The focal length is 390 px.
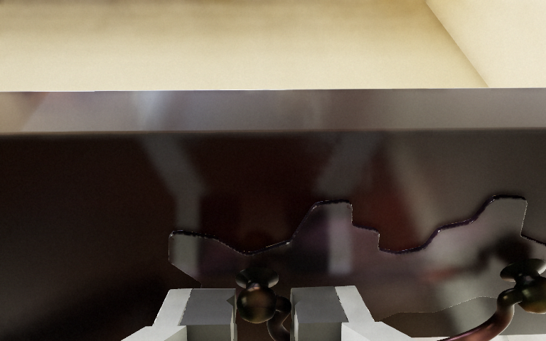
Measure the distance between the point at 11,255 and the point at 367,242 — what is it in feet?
0.246

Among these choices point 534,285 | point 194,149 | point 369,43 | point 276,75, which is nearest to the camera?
point 194,149

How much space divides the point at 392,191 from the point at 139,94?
0.158ft

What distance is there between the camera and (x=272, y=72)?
0.208 m

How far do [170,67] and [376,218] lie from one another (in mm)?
166

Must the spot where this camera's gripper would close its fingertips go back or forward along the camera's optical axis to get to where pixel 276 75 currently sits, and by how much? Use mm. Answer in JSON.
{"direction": "forward", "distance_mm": 114}

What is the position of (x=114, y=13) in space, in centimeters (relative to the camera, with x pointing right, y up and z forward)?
(-10.4, 10.4, 25.7)

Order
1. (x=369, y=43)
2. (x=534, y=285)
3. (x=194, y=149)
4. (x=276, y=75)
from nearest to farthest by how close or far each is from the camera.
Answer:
1. (x=194, y=149)
2. (x=534, y=285)
3. (x=276, y=75)
4. (x=369, y=43)

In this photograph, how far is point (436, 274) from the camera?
0.092m

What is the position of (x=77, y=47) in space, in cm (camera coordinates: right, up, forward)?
(-11.3, 7.1, 22.5)

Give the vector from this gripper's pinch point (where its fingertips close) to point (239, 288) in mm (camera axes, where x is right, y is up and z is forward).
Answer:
(-6, 6, 1)

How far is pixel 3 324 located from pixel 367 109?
0.363 ft

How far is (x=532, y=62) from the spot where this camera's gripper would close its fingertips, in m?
0.160

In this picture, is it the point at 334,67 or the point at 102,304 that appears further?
the point at 334,67

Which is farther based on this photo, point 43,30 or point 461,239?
point 43,30

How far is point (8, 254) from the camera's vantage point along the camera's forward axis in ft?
0.270

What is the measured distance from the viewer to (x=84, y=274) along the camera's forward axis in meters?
0.089

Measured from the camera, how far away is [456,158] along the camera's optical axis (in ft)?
0.217

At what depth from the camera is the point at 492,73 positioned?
19.8cm

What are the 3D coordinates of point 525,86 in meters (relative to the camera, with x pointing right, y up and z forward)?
(0.113, 0.038, 0.175)

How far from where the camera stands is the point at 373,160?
0.066 meters

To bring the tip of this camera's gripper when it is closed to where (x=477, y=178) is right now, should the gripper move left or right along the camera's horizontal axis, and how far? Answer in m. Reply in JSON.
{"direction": "right", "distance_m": 0.039}

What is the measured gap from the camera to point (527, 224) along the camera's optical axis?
0.264 feet

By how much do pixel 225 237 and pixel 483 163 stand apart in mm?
50

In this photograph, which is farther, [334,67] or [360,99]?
[334,67]

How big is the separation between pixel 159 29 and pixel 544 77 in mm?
206

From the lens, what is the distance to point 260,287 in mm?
84
